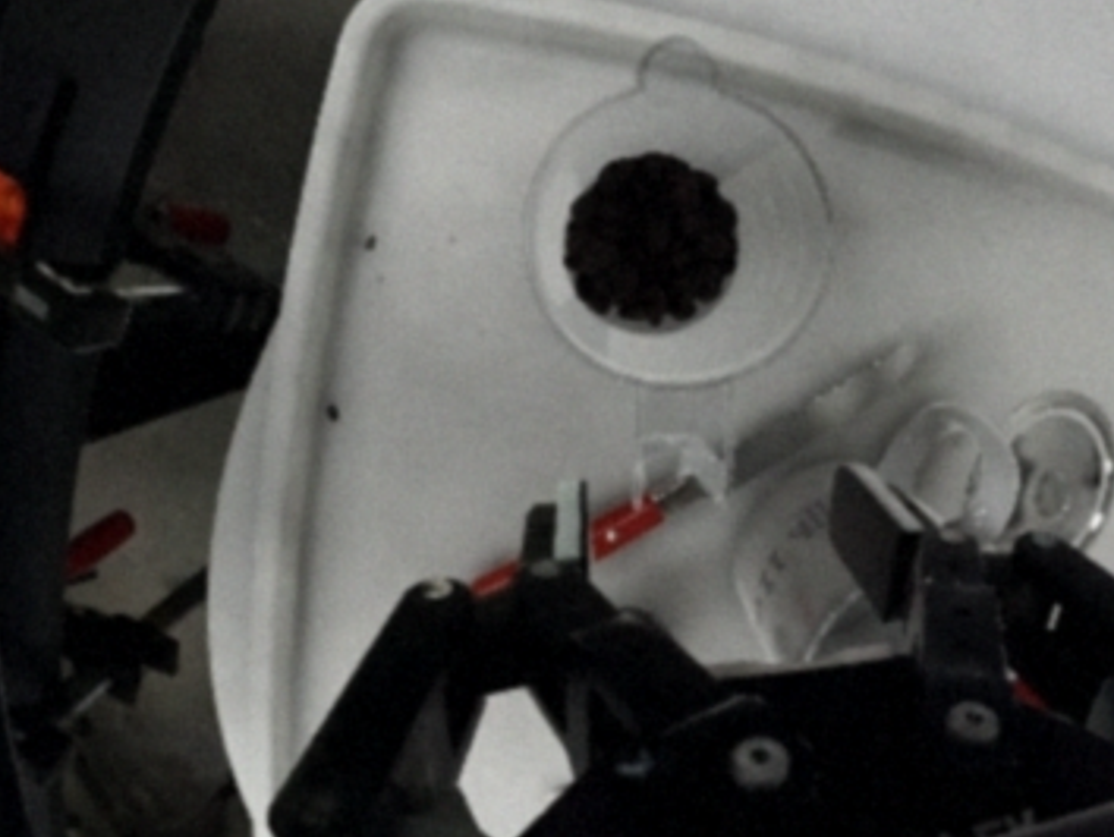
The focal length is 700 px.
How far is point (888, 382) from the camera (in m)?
0.268
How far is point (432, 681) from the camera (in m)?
0.089
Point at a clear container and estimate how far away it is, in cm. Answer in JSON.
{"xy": [759, 155], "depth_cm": 20.0}
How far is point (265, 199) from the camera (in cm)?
96.7
